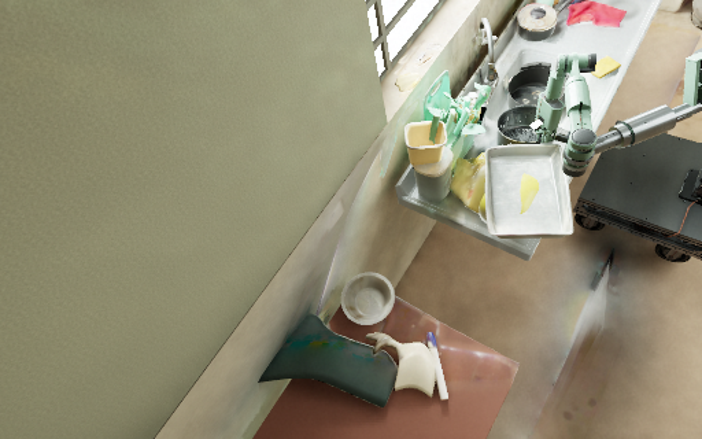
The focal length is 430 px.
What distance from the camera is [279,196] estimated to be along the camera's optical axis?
3.753ft

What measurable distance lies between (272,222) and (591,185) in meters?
1.658

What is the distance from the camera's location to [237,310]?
3.943 ft

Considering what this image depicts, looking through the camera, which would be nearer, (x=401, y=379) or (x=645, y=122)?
(x=645, y=122)

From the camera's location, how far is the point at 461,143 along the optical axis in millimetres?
1626

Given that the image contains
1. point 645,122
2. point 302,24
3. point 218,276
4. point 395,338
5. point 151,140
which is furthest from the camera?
point 395,338

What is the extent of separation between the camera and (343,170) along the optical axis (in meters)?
1.377

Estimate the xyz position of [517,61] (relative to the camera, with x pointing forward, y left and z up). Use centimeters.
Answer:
(199.1, -77.1, 73.3)

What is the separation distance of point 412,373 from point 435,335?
0.561 ft

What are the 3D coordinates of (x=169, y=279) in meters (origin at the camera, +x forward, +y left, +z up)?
(0.933, 0.394, -0.129)

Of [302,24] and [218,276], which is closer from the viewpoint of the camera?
[302,24]

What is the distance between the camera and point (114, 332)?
867 millimetres

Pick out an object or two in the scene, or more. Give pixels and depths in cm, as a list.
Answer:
- metal baking tray (507,217): 146.3 cm
- yellow-tan tub (427,148): 144.2 cm
- white bowl (372,291): 164.7 cm
- dark green sack (340,372): 144.5 cm

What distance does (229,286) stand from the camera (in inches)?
44.23

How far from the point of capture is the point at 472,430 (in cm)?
135.5

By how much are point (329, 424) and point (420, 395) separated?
0.319 m

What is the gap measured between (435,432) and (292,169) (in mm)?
945

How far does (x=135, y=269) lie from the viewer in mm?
845
